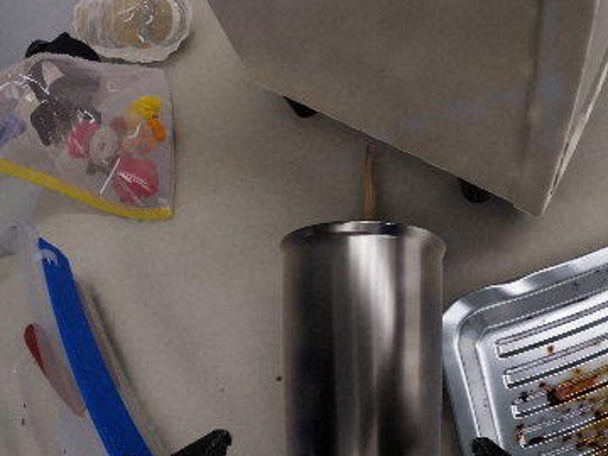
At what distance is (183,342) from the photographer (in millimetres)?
184

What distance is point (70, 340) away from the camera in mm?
140

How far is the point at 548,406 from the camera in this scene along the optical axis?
11.2cm

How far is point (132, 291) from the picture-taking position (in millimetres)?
211

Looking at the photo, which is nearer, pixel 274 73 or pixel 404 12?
pixel 404 12

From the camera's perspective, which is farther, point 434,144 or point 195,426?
point 195,426

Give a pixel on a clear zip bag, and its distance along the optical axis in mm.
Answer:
[124, 120], 230 mm

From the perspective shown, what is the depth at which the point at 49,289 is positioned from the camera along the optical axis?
0.504ft

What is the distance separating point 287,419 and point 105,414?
73 mm

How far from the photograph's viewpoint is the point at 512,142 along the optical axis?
10.2cm

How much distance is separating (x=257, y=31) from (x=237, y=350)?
14.6 centimetres

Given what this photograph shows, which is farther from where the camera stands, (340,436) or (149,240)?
(149,240)

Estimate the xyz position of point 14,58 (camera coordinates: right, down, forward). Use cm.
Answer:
(-50.6, -25.1, 48.1)

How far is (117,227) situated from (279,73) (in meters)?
0.150

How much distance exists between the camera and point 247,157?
0.737 feet

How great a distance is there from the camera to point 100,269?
23.0cm

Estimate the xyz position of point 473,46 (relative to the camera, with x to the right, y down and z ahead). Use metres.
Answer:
(0.042, -0.046, 0.082)

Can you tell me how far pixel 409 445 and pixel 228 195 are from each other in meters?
0.162

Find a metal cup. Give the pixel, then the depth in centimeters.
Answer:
(375, 279), 10.6 centimeters
